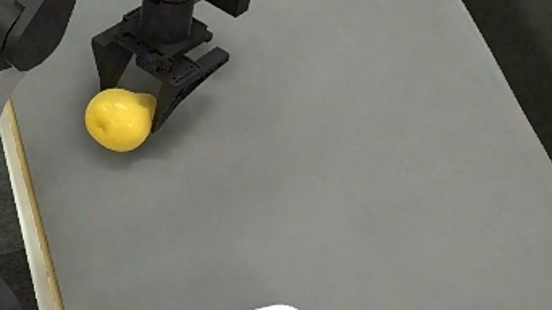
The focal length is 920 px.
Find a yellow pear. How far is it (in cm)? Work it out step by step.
Position in the image: (113, 128)
Edge pixels: (85, 113), (151, 126)
Size in pixels = sqrt((151 - 85)^2 + (126 - 113)^2) = 67 px
Real size ≈ 7.5 cm
Distance from the camera = focal length * real size / size in pixels = 920 * 7.5 / 67 = 103.0 cm
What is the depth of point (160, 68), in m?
1.002
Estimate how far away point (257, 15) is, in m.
1.183
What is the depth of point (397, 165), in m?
1.088
